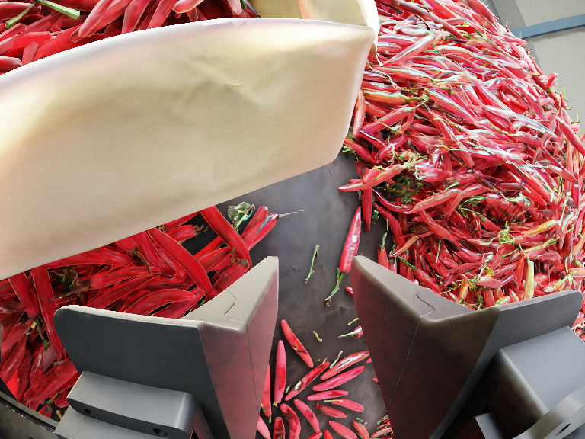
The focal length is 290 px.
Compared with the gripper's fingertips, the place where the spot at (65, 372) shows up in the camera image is lower.
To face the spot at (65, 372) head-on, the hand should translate 0.227 m to the left and 0.146 m down.
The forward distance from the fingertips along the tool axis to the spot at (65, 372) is 0.032 m.
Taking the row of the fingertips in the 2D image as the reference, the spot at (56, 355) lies below it.
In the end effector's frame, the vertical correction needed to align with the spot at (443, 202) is 0.068 m down.
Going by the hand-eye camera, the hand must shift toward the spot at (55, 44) up.
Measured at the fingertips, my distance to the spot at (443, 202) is 0.425 m.
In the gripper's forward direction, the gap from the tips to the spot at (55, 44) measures 0.078 m.
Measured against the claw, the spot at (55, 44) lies left.
